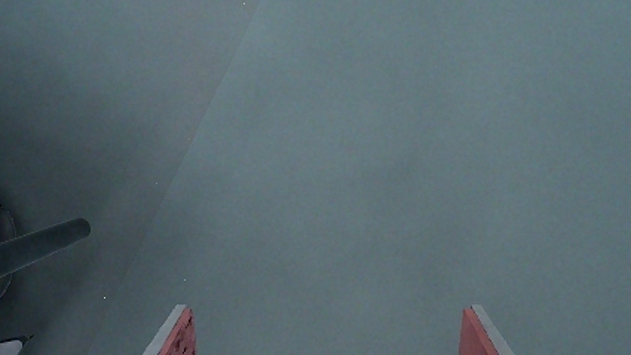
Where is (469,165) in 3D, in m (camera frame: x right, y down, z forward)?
(0.199, -0.015, 0.499)

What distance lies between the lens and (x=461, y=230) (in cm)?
50.5

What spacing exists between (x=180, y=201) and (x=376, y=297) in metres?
0.272

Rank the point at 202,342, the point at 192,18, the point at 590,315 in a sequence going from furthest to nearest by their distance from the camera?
the point at 590,315, the point at 202,342, the point at 192,18

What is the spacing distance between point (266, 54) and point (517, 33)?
31.8 cm

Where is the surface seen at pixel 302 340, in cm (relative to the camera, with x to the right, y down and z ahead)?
(-1.7, 20.8, 50.1)

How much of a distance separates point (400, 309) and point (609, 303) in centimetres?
29.9

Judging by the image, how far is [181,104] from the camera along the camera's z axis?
18.40 inches

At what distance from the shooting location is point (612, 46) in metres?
0.501

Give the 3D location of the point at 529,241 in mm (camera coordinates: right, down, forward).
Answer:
(285, 85, 513)

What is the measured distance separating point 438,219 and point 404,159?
9.0 cm

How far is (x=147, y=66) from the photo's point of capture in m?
0.461

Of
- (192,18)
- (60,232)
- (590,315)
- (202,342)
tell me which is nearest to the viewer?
(60,232)

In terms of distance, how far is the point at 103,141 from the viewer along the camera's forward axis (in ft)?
1.523

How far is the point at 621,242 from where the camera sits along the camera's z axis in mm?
523

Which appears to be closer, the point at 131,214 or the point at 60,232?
the point at 60,232

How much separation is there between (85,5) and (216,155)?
0.219 meters

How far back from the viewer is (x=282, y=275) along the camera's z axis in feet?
1.614

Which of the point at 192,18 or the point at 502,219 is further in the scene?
the point at 502,219

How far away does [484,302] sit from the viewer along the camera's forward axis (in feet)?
1.690

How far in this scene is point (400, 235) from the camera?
499mm

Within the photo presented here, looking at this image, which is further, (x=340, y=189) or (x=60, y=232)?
(x=340, y=189)

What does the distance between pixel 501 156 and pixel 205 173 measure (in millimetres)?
374
